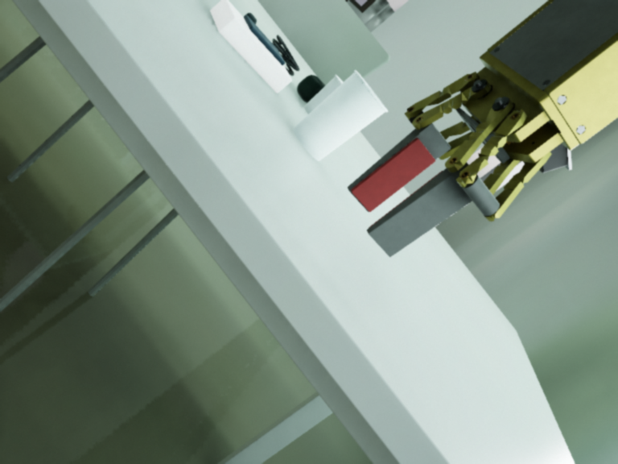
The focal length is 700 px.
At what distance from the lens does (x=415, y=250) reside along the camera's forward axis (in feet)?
3.127

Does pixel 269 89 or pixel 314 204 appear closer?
pixel 314 204

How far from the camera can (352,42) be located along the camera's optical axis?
5.033ft

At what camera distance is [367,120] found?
73.2 centimetres

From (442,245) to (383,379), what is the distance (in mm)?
980

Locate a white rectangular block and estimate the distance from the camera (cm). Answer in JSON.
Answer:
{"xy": [266, 61], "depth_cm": 80.3}

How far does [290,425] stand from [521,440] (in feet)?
3.067

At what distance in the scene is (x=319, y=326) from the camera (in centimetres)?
41.8

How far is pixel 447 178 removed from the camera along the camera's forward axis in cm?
40.0

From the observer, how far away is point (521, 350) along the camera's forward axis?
1316 mm

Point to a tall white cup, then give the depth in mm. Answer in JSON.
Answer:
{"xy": [323, 134], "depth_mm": 731}

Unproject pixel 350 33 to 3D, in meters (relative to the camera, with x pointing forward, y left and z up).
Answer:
(1.536, -0.091, 0.435)

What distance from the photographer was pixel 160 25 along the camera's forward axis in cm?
54.2

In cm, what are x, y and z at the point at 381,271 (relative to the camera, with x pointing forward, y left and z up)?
(63.5, -6.5, -3.6)

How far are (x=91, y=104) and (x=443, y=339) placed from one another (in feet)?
3.988

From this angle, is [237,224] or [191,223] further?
[191,223]

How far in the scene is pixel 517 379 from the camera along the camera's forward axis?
952 millimetres

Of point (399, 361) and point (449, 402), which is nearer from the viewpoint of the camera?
point (399, 361)

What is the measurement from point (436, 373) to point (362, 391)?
14.8cm
